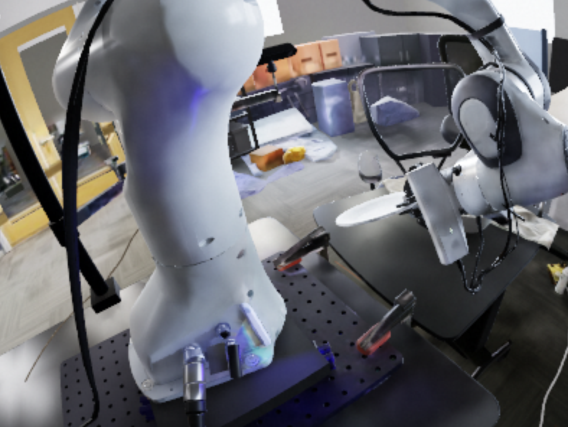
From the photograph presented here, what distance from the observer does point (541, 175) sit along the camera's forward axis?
29.5 centimetres

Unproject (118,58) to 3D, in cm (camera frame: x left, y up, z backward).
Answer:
(10.4, 10.3, -18.2)

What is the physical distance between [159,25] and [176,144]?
0.311 ft

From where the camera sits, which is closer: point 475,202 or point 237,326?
point 237,326

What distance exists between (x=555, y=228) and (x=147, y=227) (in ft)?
2.734

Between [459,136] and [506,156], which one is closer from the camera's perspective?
[506,156]

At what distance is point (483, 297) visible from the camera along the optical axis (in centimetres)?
51.8

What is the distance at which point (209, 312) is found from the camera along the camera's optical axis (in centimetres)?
32.1

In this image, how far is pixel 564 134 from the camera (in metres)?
0.268

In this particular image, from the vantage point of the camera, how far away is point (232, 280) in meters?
0.328

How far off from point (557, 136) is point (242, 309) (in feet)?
1.275

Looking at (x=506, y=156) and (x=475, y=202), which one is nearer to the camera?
(x=506, y=156)

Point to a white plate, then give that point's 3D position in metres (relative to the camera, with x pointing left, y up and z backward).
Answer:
(358,212), at (-0.166, 0.003, -0.735)

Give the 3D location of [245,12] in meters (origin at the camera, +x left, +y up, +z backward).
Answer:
(0.022, 0.127, -0.183)

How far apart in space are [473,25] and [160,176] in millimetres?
443

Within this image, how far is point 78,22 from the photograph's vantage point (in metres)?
0.233

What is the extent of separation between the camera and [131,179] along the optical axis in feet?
0.836

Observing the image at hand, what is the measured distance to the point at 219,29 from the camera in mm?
174
